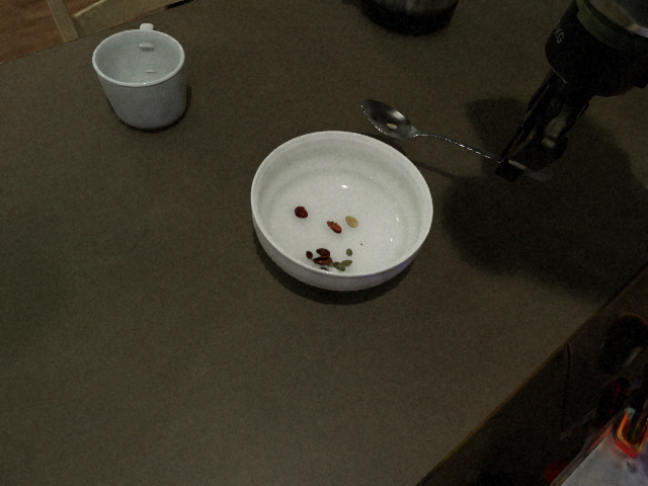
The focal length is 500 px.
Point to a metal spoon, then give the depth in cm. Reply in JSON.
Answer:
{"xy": [404, 131], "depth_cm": 52.4}

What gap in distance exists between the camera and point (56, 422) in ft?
1.27

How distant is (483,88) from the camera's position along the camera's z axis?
0.66 meters

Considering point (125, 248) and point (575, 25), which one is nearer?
point (575, 25)

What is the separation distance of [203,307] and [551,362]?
1.29 meters

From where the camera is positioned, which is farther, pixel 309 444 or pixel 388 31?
pixel 388 31

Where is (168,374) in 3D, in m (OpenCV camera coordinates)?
(-0.128, 0.108, 0.416)

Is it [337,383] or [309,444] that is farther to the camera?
[337,383]

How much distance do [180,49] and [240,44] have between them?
0.15m

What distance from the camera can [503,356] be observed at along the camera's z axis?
453 millimetres

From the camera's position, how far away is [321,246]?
19.09 inches

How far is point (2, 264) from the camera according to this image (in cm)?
45.5

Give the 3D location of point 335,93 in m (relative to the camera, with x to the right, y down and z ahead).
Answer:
(0.014, -0.186, 0.627)

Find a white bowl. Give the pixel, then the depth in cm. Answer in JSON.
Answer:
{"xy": [345, 169], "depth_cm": 51.8}

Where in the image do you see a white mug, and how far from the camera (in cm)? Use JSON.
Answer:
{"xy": [153, 78], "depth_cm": 58.6}

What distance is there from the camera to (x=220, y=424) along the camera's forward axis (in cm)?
39.8

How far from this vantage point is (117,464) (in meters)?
0.38

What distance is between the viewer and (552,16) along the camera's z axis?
0.77m

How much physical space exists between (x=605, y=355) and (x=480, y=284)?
119.8cm

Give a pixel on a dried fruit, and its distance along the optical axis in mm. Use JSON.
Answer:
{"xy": [324, 257], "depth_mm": 467}
